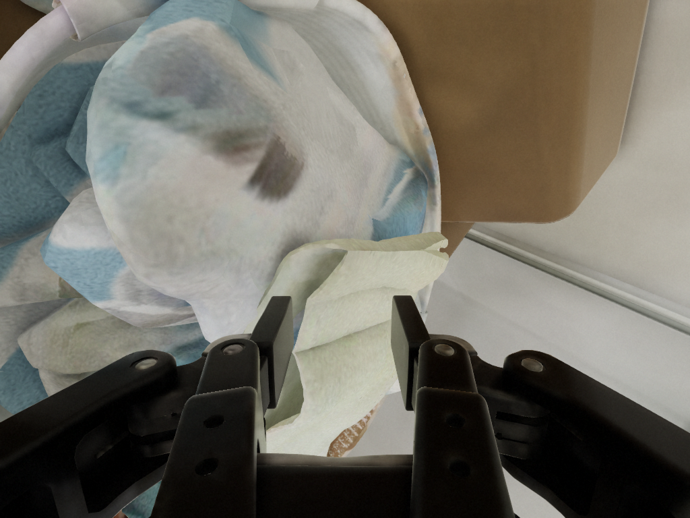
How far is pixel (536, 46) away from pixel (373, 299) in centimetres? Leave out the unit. 21.0
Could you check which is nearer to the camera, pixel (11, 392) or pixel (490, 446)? pixel (490, 446)
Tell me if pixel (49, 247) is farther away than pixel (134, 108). Yes.
